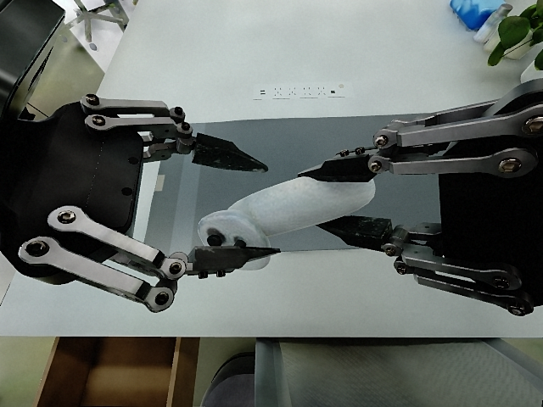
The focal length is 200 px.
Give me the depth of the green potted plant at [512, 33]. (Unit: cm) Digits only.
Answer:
48.6
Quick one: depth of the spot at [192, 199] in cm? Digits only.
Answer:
45.1
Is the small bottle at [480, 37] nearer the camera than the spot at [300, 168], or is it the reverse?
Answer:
spot at [300, 168]
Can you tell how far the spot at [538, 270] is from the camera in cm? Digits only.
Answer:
8.0
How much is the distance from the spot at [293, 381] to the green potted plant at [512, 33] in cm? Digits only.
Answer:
89.4
